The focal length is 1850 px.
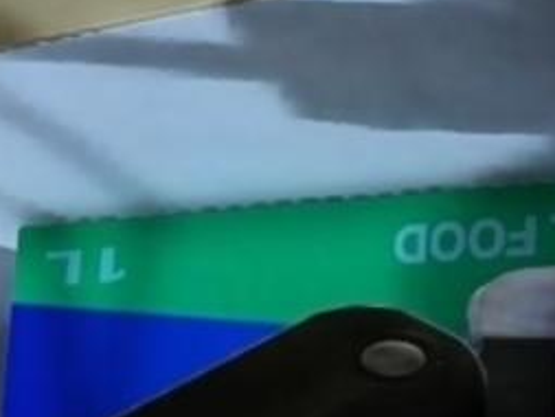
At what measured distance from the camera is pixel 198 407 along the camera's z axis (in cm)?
11.5

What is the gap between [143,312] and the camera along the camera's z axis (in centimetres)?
27.0

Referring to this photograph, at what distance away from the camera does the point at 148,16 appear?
0.183m

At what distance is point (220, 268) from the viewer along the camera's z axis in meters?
0.264

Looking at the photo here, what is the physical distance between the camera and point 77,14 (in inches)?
7.44

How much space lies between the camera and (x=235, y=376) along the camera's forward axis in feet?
0.387

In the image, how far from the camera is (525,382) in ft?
0.423

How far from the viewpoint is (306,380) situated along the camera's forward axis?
0.118 meters

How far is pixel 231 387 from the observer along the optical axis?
0.383 feet
